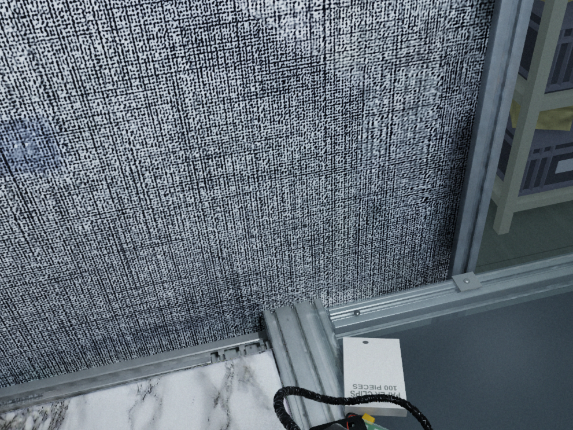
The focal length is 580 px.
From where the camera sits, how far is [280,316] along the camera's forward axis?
2.763 ft

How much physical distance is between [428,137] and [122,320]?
47.9cm

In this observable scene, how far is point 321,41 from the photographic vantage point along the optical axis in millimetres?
617

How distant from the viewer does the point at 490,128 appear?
2.437ft

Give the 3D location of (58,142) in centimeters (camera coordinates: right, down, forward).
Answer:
(-24.0, -7.6, 61.7)

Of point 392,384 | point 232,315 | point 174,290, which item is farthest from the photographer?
point 232,315

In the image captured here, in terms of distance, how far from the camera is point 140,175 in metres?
0.666

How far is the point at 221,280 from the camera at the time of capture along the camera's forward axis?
798 millimetres

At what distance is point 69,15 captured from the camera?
21.35 inches

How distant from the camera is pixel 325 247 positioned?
2.643ft

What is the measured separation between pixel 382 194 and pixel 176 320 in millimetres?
341

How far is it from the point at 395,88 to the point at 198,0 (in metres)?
0.246

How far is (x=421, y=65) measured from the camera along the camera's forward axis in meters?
0.665

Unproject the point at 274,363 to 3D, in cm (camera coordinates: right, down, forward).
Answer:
(-1.6, 20.2, 78.0)

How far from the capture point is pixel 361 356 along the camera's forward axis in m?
0.753

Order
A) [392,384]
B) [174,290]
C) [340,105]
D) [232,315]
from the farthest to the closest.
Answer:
[232,315] → [174,290] → [392,384] → [340,105]

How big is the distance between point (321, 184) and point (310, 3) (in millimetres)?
228

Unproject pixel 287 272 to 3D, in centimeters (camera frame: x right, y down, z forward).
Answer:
(0.2, 8.1, 81.9)

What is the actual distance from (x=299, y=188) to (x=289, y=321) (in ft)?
0.700

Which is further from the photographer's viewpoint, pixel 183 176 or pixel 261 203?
pixel 261 203

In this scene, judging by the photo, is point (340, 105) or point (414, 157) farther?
point (414, 157)

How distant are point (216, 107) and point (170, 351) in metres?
0.400

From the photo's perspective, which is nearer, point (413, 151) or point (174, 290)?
point (413, 151)
